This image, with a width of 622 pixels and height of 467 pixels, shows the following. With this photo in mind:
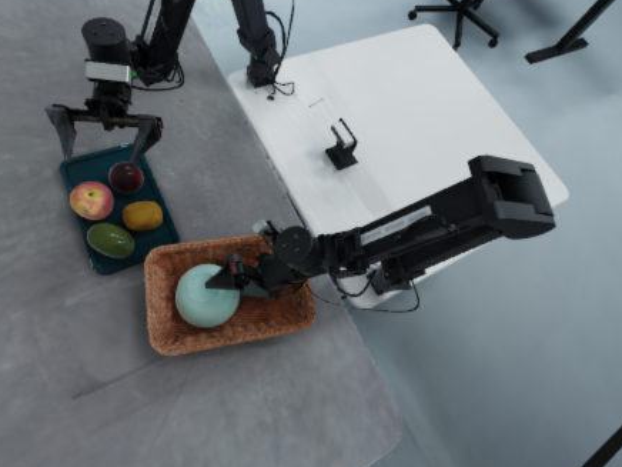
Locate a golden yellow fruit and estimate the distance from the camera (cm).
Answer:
(131, 216), 71.0 cm

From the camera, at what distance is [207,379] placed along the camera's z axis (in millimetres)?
677

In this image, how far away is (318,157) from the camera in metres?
0.922

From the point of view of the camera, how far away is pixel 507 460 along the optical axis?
1.474 m

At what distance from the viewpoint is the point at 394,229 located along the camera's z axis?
0.534 m

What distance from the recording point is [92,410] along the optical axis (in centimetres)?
62.1

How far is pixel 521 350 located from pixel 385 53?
140.5cm

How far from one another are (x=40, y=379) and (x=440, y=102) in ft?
3.684

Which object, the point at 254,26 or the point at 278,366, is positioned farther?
the point at 254,26

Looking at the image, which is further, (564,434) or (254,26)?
(564,434)

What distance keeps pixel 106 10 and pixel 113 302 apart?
77.3cm

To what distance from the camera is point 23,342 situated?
2.091 ft

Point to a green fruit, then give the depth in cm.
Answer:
(116, 240), 68.4 cm

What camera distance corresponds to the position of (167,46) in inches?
25.99

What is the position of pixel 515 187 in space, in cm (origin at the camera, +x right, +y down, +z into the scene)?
(26.2, -5.9, 47.7)

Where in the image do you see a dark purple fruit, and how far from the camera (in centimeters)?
[129,180], 73.1 centimeters

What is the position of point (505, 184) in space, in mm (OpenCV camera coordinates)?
(254, -63, 486)

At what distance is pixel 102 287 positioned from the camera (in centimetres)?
69.9

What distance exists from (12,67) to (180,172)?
45.2 centimetres

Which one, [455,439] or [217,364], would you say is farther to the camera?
[455,439]
